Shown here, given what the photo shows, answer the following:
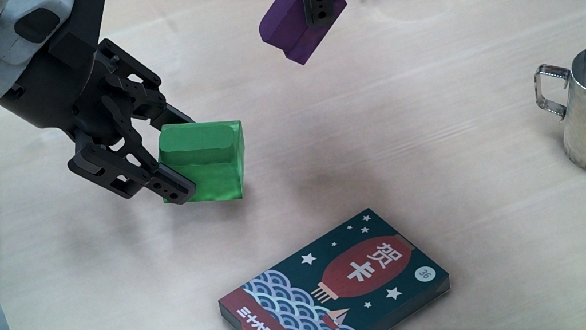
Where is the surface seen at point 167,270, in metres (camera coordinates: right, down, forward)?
(-0.098, 0.082, 1.278)

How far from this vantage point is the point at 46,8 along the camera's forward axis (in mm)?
1162

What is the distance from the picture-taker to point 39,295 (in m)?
1.269

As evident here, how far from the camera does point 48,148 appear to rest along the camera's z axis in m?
1.395

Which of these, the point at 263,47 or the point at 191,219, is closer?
the point at 191,219

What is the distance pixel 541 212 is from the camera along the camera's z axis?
4.228 feet

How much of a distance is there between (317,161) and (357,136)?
0.044 metres

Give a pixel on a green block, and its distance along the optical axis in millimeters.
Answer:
(213, 158), 1261 millimeters

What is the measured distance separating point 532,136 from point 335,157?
0.164m

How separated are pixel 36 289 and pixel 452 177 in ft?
1.125

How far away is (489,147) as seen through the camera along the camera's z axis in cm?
134.9

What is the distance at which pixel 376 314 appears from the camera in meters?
1.201

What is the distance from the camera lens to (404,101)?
4.593 ft

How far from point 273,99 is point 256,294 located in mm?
244

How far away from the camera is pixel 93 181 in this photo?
1.227 m

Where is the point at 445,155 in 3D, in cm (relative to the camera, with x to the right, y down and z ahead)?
(12.5, -0.8, 134.6)

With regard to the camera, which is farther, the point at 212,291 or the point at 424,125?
the point at 424,125

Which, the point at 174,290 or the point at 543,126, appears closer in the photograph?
the point at 174,290
